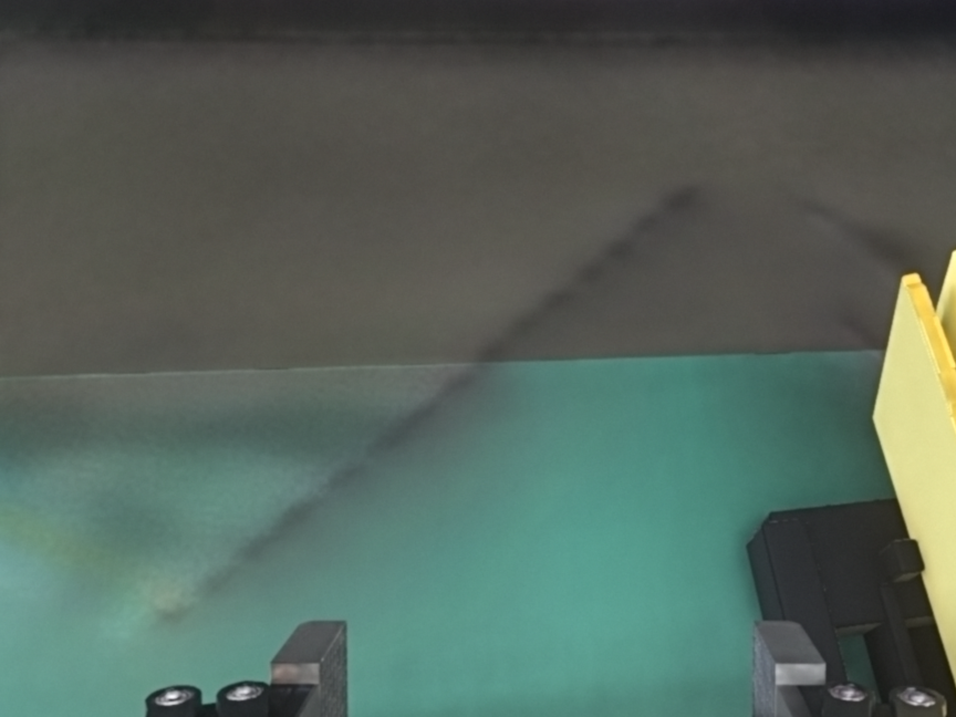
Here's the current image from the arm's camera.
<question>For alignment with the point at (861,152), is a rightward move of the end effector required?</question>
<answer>yes</answer>
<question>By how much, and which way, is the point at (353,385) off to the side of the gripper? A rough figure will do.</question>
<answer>3 in left</answer>
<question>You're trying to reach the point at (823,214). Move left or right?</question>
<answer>right</answer>
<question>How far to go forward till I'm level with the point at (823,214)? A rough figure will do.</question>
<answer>10 in</answer>
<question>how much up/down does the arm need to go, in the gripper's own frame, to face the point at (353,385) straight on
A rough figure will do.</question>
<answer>1 in up</answer>
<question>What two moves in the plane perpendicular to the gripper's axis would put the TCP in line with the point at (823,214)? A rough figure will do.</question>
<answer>5 in right, 4 in up</answer>
